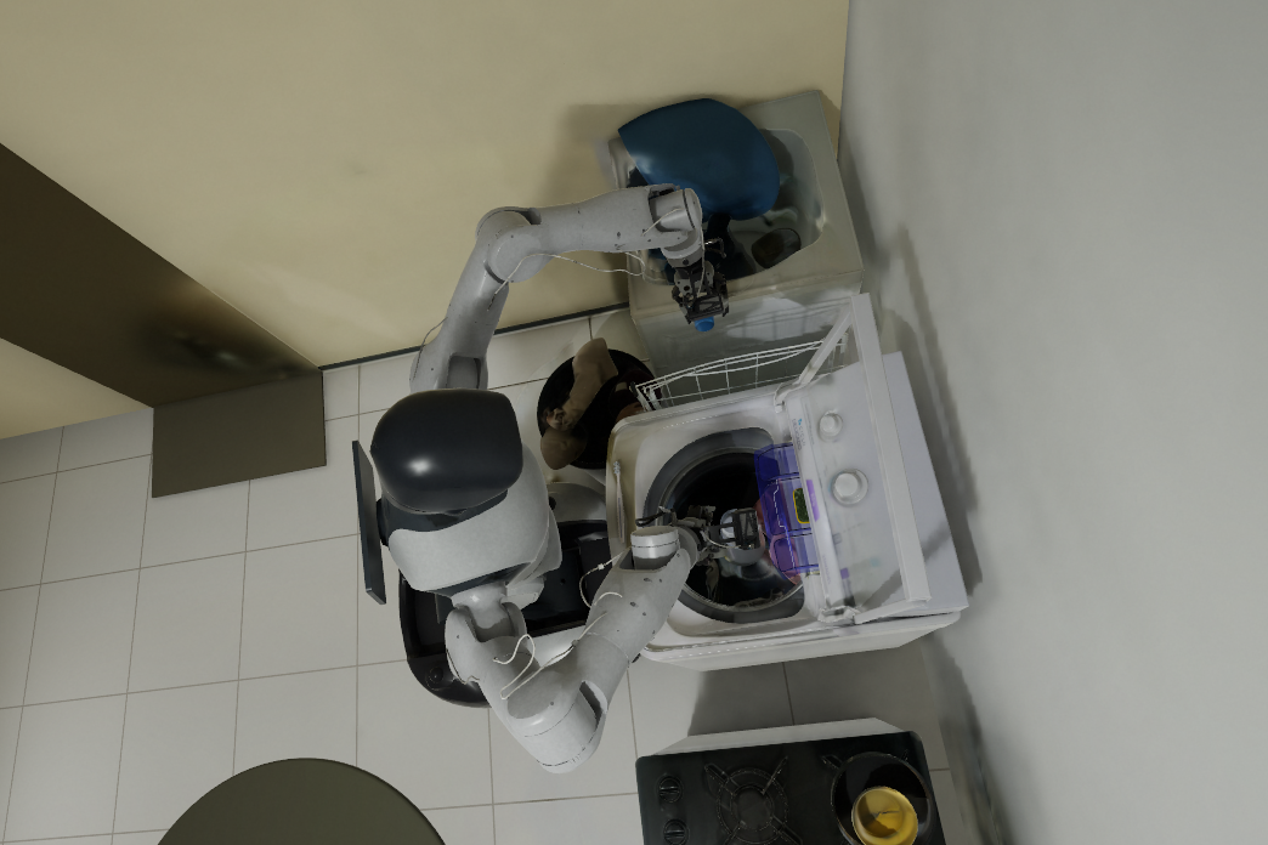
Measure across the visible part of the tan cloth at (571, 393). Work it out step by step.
Real span ~ 27.8 cm
Edge pixels: (547, 422), (608, 349)
Apparent span = sqrt((608 - 547)**2 + (422 - 349)**2) = 95 px
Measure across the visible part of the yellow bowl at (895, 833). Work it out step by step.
Real span ~ 10.9 cm
Edge pixels: (863, 842), (906, 798)
Apparent span = sqrt((906 - 863)**2 + (842 - 798)**2) = 62 px
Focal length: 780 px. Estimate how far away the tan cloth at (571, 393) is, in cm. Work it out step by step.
Distance from the camera = focal length * real span / apparent span = 780 * 27.8 / 95 = 228.3 cm
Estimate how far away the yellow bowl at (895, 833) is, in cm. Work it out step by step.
Distance from the camera = focal length * real span / apparent span = 780 * 10.9 / 62 = 137.1 cm
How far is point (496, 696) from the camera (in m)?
1.115
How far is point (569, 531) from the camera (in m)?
2.315
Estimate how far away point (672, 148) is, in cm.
183.3
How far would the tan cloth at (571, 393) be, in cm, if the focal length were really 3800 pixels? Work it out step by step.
Distance from the camera = focal length * real span / apparent span = 3800 * 27.8 / 95 = 1112.0 cm
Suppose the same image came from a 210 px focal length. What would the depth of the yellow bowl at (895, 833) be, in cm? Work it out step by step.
Distance from the camera = focal length * real span / apparent span = 210 * 10.9 / 62 = 36.9 cm
